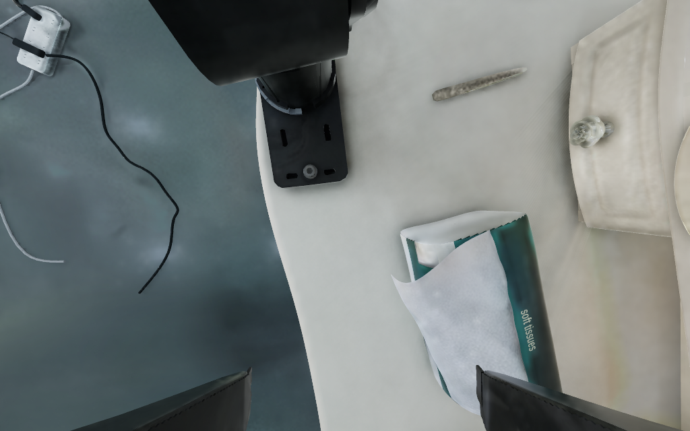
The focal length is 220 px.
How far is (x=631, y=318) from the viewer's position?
0.247 m

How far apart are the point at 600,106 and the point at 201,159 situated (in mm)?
1129

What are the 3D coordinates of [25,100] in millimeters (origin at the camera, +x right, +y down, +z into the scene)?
(-1292, -465, 904)

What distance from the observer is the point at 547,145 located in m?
0.228

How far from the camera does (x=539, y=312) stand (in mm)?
168

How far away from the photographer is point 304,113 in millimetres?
202

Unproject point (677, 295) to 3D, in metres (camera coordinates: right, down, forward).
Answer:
(0.368, 0.089, 0.247)

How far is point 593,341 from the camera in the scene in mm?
248

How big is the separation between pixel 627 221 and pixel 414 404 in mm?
265

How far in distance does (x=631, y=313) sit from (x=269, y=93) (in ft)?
1.443

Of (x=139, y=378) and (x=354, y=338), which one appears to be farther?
(x=139, y=378)

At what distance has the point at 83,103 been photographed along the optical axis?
2.994 feet

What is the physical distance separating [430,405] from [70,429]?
173.9 cm

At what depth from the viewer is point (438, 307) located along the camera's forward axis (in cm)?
15.6

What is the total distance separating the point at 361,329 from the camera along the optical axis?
237 mm

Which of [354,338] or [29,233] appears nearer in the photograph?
[354,338]

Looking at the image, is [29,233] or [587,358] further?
[29,233]

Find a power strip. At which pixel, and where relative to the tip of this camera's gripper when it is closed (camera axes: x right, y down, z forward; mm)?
(44,42), offset (-1167, -724, 794)
